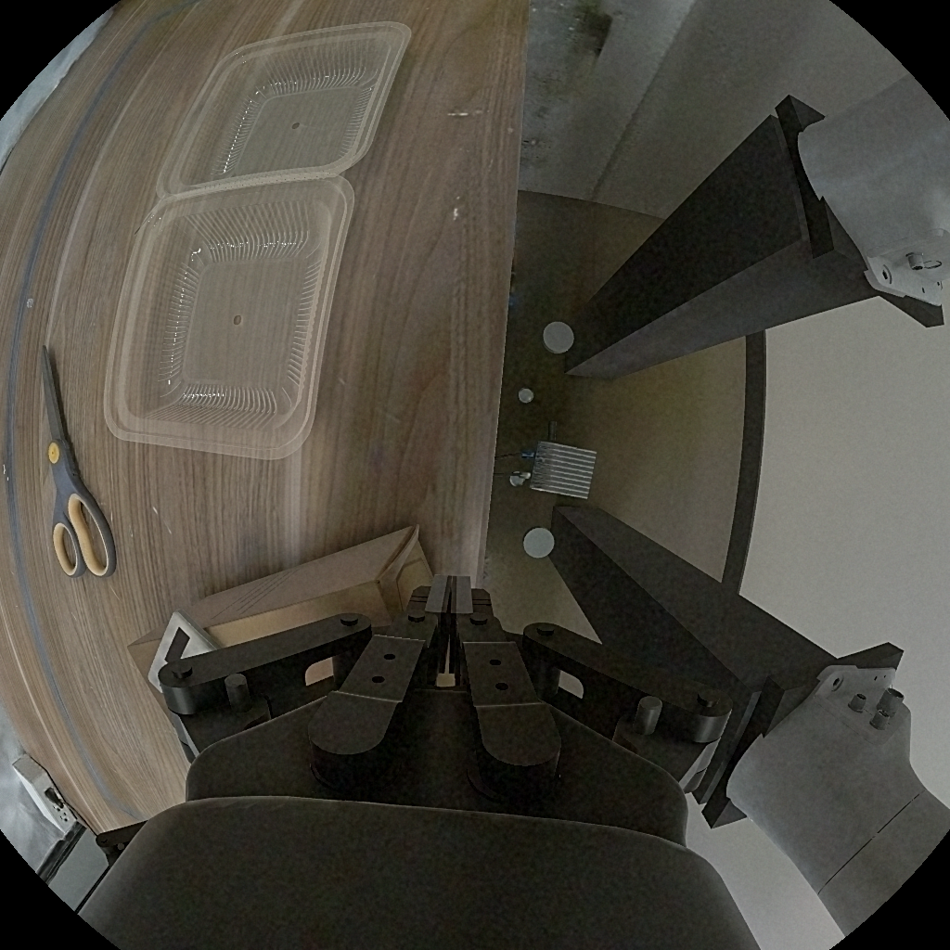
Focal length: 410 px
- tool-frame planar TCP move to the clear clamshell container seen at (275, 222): 106 millimeters to the left; 191 millimeters up
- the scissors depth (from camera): 205 millimeters
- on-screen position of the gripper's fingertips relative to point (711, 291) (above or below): below
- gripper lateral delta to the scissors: 289 millimeters to the left
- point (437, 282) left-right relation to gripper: left
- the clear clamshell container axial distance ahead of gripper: 60 millimeters
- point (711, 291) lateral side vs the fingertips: right
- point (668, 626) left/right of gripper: right
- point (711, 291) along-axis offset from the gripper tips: 230 millimeters
